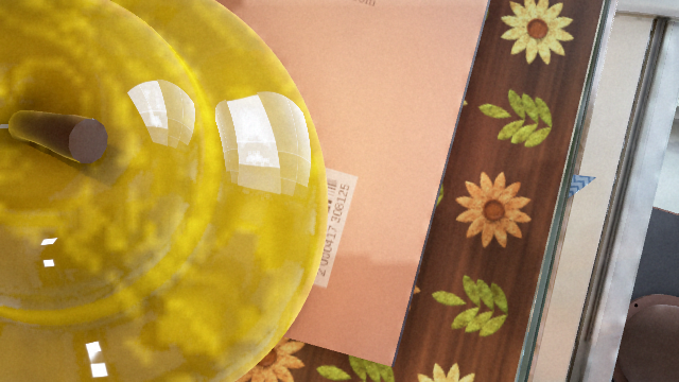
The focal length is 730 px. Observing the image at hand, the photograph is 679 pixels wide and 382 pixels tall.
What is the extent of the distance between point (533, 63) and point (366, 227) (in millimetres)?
83

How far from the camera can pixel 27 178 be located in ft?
0.320

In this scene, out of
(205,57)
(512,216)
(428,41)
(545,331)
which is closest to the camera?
(205,57)

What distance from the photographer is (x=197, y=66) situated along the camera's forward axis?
131 mm

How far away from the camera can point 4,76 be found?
0.099m

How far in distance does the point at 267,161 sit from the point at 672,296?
49.86 inches

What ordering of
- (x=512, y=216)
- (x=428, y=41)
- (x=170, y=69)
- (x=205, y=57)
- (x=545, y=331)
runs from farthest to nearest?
(x=545, y=331) → (x=512, y=216) → (x=428, y=41) → (x=205, y=57) → (x=170, y=69)

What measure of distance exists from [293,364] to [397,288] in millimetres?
45

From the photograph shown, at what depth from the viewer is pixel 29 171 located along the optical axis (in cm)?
9.8

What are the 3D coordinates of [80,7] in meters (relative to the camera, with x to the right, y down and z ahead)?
(-0.037, -0.026, 0.103)

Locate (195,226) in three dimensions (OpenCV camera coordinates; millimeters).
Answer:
(-23, 6, 119)

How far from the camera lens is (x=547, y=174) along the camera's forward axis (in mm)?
234

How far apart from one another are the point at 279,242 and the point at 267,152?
0.017 m

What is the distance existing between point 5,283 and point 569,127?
18.3cm

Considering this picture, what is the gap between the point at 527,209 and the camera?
232 mm

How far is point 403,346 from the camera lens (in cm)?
22.5

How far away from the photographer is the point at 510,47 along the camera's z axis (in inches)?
9.36

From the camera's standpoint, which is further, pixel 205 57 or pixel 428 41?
pixel 428 41

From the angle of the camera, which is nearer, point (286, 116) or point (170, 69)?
point (170, 69)

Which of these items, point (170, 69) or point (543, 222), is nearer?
point (170, 69)

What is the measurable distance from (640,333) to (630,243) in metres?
0.502

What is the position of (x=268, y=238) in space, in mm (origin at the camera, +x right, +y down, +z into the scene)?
(-13, 9, 136)

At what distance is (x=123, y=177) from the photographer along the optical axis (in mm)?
100
